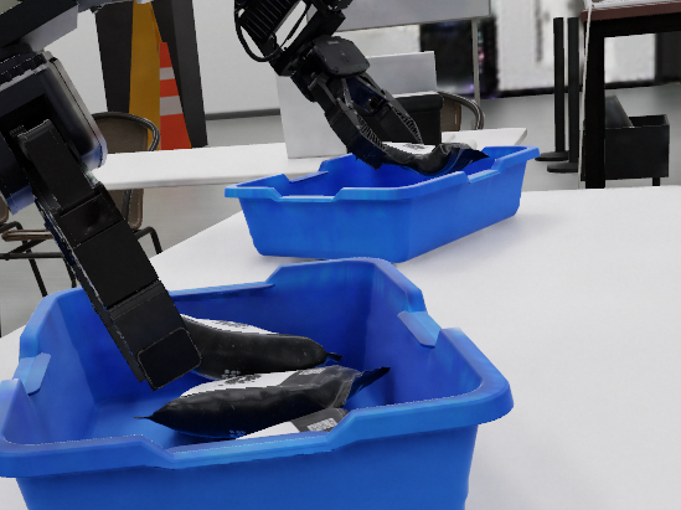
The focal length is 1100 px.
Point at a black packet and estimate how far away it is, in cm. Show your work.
Position in the image: (314, 387)
Opposite edges: (158, 423), (378, 379)
Span in pixels = √((378 - 158)² + (423 - 379)²) = 224 px
Real span ≈ 13.8 cm
Distance from the camera = focal length · real span / span in pixels = 1100 · 13.8 / 224 = 67.8 cm
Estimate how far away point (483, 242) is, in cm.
116.7
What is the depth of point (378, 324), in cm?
71.9
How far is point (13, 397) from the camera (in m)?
0.535
